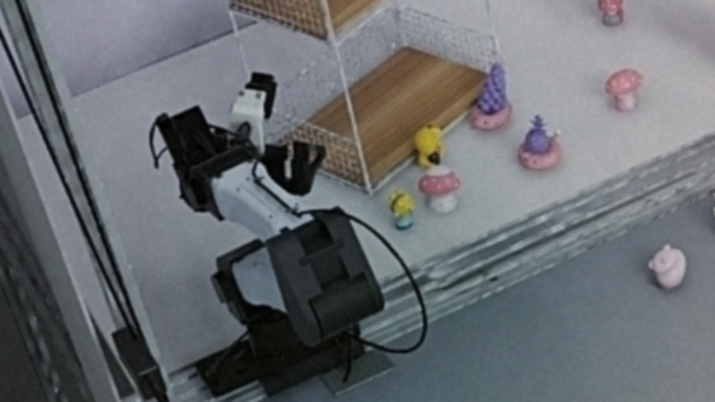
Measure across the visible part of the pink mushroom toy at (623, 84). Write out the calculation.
Physical span ~ 6.2 cm
Opposite edges: (618, 111), (627, 68)
Span in the image = sqrt((627 - 618)**2 + (111 - 68)**2) = 44 px
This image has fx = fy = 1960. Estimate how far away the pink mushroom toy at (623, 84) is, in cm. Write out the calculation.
Distance = focal length * physical span / span in the image = 1960 * 6.2 / 44 = 276.2 cm
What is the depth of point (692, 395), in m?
2.261
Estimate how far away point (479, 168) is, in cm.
266.7
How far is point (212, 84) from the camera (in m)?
2.945
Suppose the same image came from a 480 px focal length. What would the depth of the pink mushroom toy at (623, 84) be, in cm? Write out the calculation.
Distance = focal length * physical span / span in the image = 480 * 6.2 / 44 = 67.6 cm
